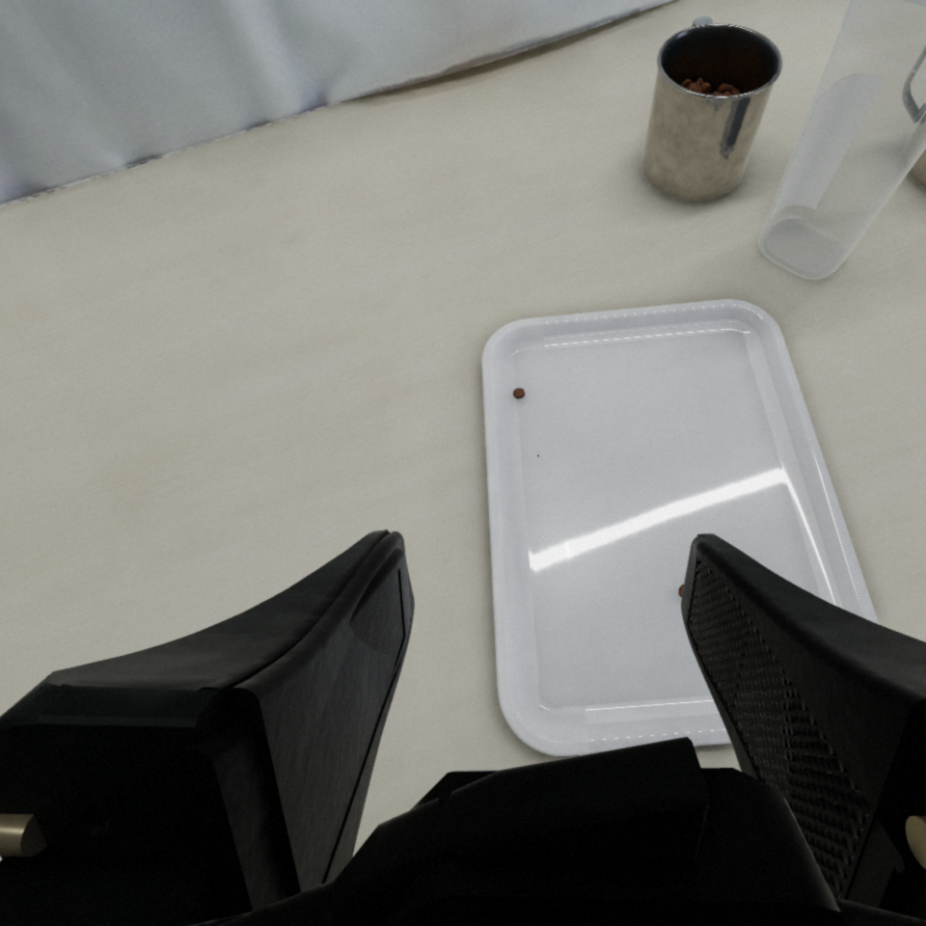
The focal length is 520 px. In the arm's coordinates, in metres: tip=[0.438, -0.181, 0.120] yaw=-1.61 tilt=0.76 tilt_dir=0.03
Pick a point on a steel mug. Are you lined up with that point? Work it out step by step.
Steel mug: pixel (696, 138)
Where the gripper would land if lowered straight down: (552, 634)
Error right in the picture: about 0.101 m
Error up in the picture: about 0.323 m
Picture right, in the arm's axes = (cos(yaw), sin(yaw)) = (cos(-1.61), sin(-1.61)) = (-0.039, -0.999)
Picture up, in the arm's axes = (-sin(yaw), cos(yaw)) = (0.999, -0.039)
Move = error right * picture right + error up * picture up = 0.101 * (-0.039, -0.999) + 0.323 * (0.999, -0.039) = (0.319, -0.113) m
New position = tip + move = (0.438, -0.181) + (0.319, -0.113) = (0.757, -0.294) m
Distance to move = sqrt(0.319^2 + (-0.113)^2) = 0.338 m
Lined up (within 0.02 m)? 0.338 >= 0.02, so no
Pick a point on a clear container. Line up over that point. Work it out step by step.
Clear container: pixel (903, 64)
Where the gripper would land if lowered straight down: (552, 634)
Error right in the picture: about 0.162 m
Error up in the picture: about 0.238 m
Picture right, in the arm's axes = (cos(yaw), sin(yaw)) = (cos(-1.61), sin(-1.61)) = (-0.039, -0.999)
Picture up, in the arm's axes = (-sin(yaw), cos(yaw)) = (0.999, -0.039)
Move = error right * picture right + error up * picture up = 0.162 * (-0.039, -0.999) + 0.238 * (0.999, -0.039) = (0.231, -0.171) m
New position = tip + move = (0.438, -0.181) + (0.231, -0.171) = (0.669, -0.352) m
Distance to move = sqrt(0.231^2 + (-0.171)^2) = 0.287 m
Lined up already (within 0.02 m)? 0.287 >= 0.02, so no
